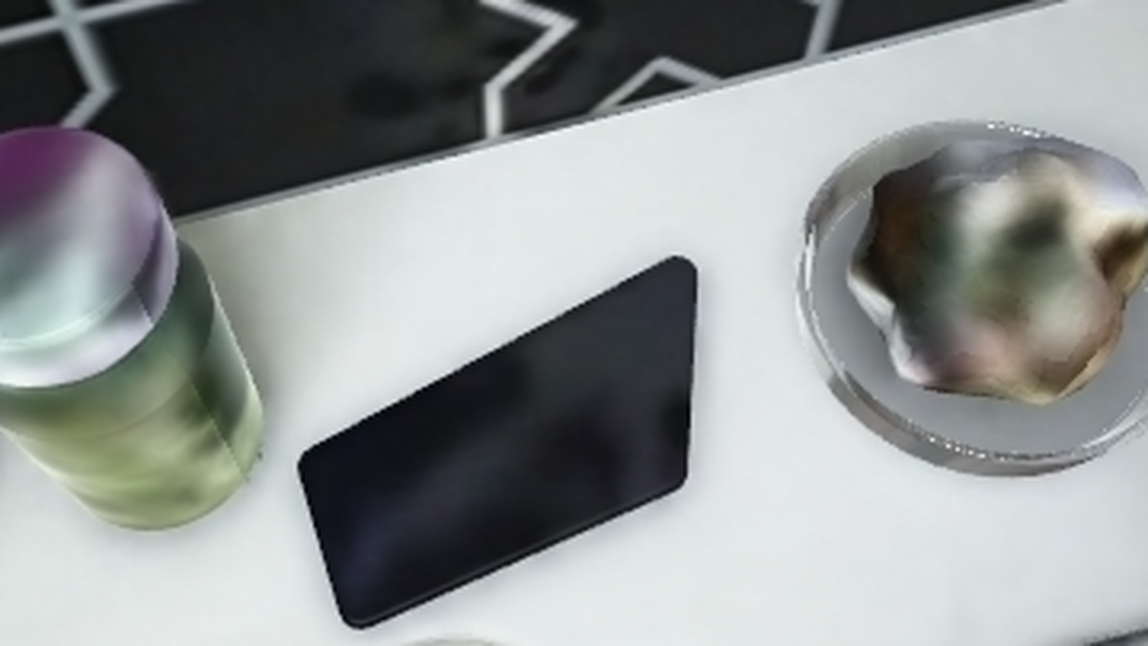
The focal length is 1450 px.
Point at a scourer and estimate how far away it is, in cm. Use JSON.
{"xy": [960, 263], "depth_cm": 37.0}
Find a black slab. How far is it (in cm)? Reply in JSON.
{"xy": [484, 484], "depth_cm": 40.0}
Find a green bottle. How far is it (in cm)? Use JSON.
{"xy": [129, 398], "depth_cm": 33.3}
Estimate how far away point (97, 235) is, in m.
0.314
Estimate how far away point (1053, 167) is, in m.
0.372
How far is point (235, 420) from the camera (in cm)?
38.3
